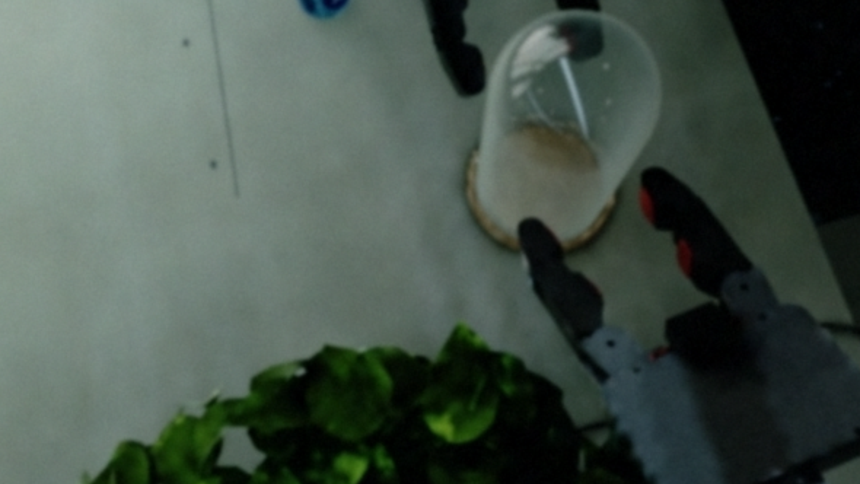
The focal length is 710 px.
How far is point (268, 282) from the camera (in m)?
0.794
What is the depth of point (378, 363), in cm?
50.0
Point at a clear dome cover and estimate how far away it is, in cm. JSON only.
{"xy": [598, 69], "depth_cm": 55.4}
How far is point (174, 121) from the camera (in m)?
0.855
